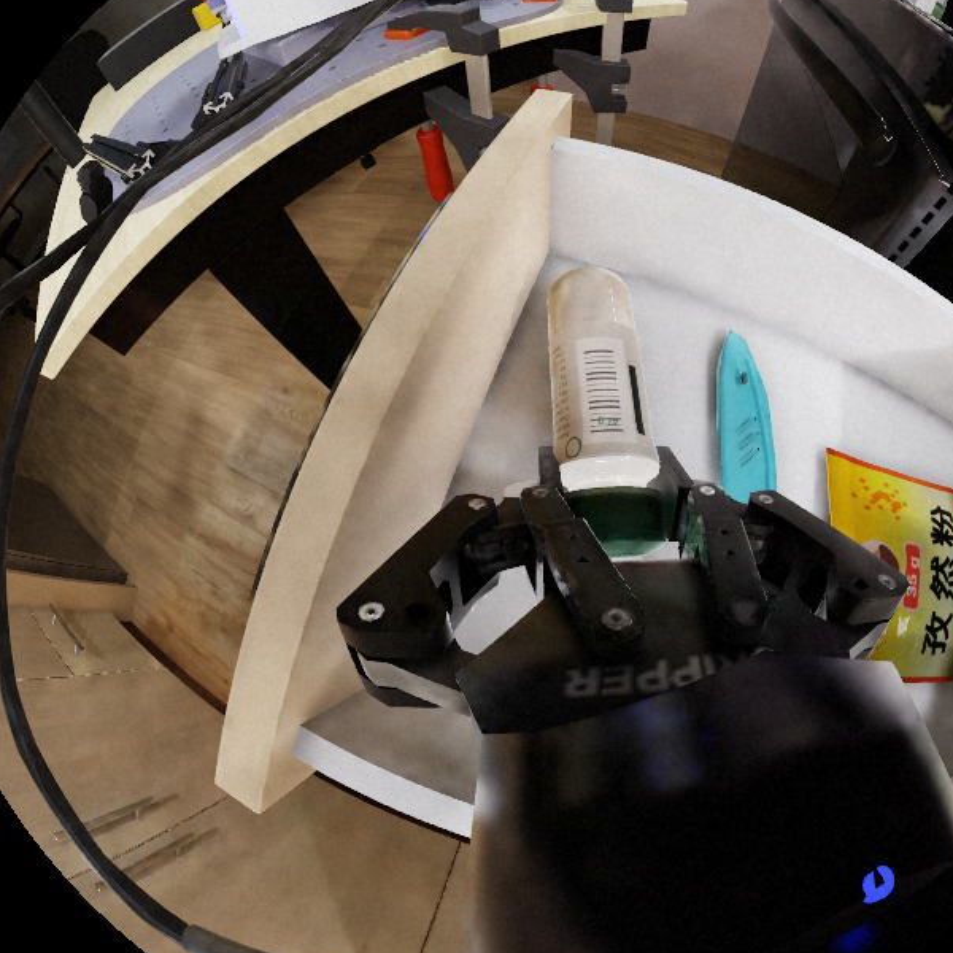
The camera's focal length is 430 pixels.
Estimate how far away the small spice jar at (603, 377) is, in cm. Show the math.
Actual span ≈ 3.5 cm
Edges: (551, 380), (643, 375)
Apparent span = √((643 − 551)² + (380 − 375)²) = 92 px
Distance from the camera = focal length × actual span / apparent span = 430 × 3.5 / 92 = 16.4 cm
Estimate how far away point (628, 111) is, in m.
1.335
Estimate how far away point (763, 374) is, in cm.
20.3
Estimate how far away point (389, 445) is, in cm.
11.6
